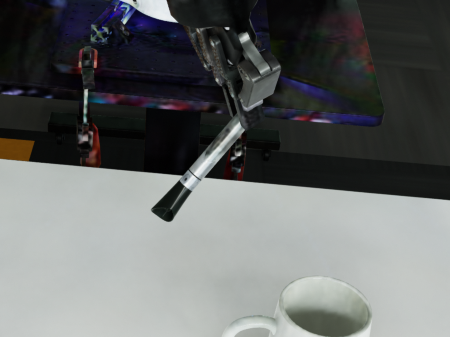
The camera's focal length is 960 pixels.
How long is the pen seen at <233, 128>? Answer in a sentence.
It comes to about 7.5 cm.
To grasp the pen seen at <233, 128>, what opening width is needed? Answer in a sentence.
It measures about 1.5 cm.
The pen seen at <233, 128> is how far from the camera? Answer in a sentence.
I'd estimate 84.6 cm.
